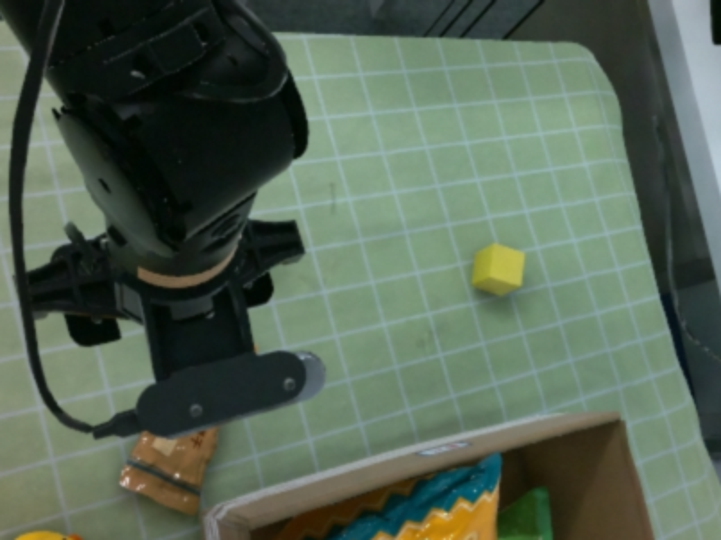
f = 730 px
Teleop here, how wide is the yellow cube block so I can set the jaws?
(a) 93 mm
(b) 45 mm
(b) 45 mm
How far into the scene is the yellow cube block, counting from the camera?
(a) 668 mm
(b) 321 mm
(a) 668 mm
